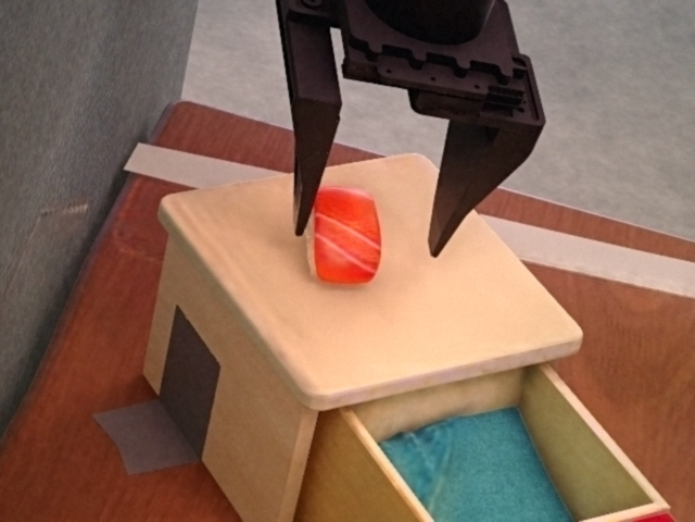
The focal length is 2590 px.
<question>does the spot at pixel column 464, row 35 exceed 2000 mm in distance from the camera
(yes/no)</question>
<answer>No</answer>
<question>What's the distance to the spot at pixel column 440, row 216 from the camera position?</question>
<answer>1167 mm</answer>
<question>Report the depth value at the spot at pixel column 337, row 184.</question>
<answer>1219 mm</answer>
